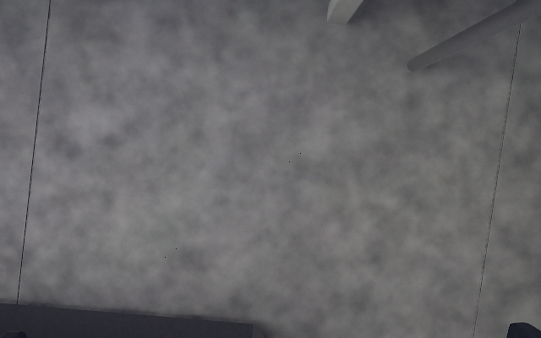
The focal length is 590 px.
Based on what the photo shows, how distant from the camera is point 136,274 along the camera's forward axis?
1.037 metres

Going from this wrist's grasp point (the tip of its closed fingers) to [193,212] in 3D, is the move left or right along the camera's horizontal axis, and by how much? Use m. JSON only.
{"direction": "left", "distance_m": 0.134}

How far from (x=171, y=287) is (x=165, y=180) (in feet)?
0.618

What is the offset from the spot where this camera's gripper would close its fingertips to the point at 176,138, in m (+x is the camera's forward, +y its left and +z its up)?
(0.916, 0.162, 0.087)

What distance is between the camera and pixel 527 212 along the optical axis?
40.67 inches

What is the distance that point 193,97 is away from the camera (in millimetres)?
1021

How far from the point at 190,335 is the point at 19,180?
0.407 metres

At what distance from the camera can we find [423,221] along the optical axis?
1033mm

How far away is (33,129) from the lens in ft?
3.356

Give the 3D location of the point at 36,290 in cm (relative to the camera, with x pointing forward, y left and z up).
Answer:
(103.8, 40.9, -21.2)

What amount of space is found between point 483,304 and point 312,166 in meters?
0.386

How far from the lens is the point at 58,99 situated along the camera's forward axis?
1.020 meters

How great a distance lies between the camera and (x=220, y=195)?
40.55 inches

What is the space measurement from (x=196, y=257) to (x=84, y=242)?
0.196 m

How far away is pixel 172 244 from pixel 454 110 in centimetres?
54.0

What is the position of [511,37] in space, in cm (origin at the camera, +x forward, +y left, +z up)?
(101.7, -41.3, 22.5)

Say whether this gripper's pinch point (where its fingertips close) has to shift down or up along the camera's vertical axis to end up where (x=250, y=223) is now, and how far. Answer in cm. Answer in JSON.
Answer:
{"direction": "down", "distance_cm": 6.1}

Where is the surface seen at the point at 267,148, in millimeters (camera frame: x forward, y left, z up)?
(1026, 5, 36)

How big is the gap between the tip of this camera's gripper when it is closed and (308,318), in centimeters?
96.4

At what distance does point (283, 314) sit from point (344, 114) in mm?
366

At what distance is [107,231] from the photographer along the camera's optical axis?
103.3 centimetres

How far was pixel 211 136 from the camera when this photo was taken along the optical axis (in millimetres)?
1024
